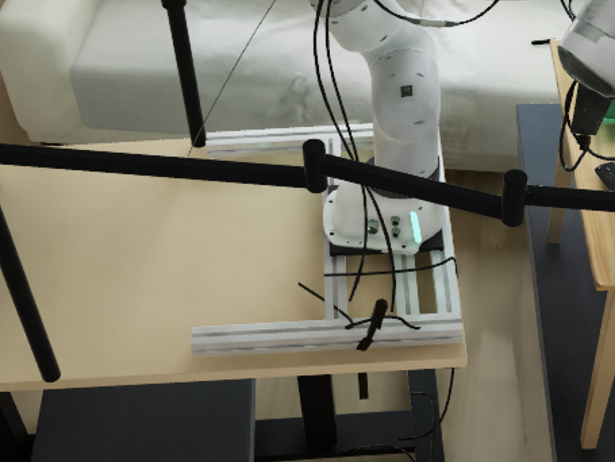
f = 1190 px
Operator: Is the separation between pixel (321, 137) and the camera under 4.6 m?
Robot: Yes.
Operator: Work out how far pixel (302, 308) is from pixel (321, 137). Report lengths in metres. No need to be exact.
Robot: Roughly 0.4 m.
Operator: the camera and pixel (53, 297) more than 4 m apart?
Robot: No.
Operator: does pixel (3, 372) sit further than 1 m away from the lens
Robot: Yes.
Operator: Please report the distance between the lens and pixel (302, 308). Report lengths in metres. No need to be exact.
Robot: Roughly 2.1 m.
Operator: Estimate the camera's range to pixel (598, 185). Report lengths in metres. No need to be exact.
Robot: Roughly 2.0 m.
